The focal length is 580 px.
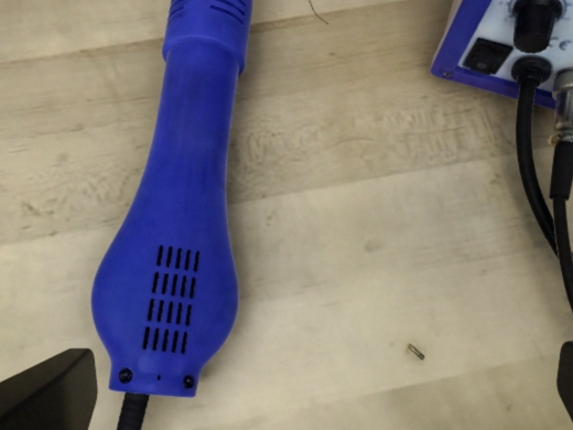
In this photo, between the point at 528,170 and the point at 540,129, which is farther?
the point at 540,129

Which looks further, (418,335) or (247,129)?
(247,129)

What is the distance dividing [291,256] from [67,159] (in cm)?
11.3

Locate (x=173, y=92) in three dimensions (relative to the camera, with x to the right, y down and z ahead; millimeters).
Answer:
(-47, -51, 237)

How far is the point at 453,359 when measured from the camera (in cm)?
24.3

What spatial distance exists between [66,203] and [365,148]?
0.139 metres

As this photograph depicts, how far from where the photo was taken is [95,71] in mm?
279

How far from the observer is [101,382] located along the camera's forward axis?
0.771ft

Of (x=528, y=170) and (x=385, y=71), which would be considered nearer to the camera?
(x=528, y=170)

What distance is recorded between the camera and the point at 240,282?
0.818 ft

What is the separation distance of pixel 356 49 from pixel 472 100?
6.2 centimetres

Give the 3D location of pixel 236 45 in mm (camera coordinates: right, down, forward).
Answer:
(-22, -74, 250)

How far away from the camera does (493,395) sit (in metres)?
0.239

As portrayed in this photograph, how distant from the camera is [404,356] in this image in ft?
0.795

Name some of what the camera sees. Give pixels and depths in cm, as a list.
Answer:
- blue hot air gun (152, 279): 20.8 cm
- black cable (527, 115): 24.9 cm

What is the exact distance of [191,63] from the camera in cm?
24.0

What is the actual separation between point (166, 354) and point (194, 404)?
0.133 ft

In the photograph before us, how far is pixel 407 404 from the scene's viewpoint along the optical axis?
0.237 metres
